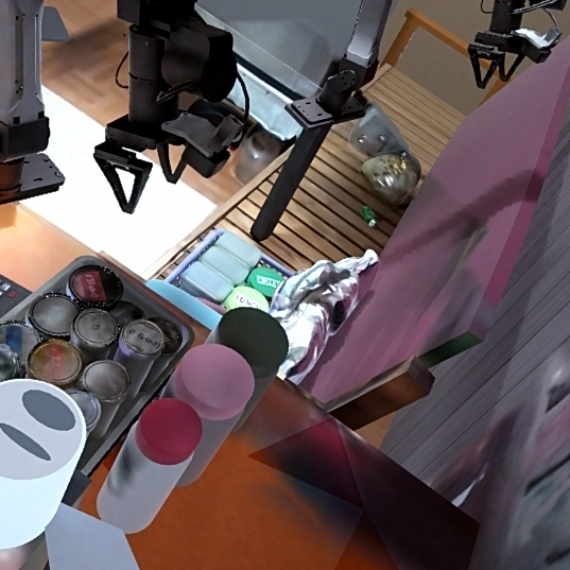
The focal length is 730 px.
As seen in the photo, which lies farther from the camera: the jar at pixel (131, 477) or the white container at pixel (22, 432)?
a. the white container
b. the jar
b
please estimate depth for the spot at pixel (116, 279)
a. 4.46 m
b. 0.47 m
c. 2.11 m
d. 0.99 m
d
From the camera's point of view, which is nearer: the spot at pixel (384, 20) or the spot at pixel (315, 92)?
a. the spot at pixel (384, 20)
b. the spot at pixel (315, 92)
a
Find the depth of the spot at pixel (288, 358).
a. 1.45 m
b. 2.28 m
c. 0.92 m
a
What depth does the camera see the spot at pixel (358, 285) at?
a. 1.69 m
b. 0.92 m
a
